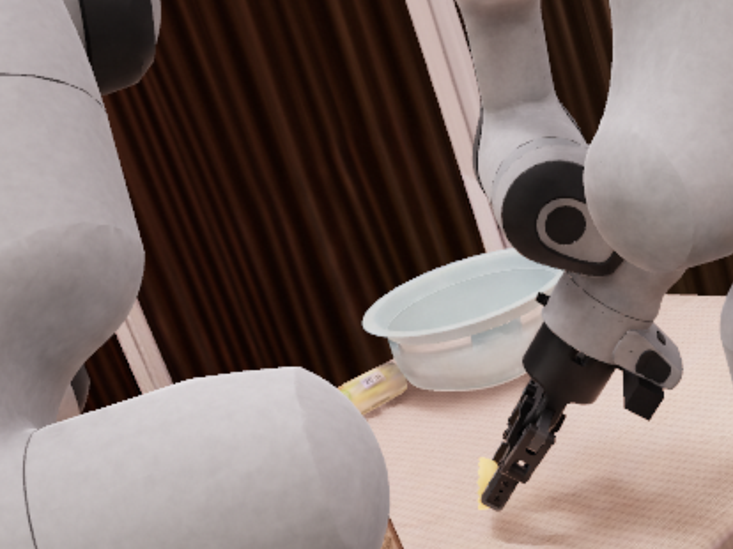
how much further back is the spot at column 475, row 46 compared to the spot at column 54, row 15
496 mm

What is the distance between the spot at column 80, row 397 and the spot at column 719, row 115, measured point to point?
545 mm

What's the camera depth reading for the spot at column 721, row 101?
797 mm

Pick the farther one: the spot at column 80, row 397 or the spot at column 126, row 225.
the spot at column 80, row 397

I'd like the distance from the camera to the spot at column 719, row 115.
796 mm

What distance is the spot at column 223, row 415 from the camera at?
560 mm

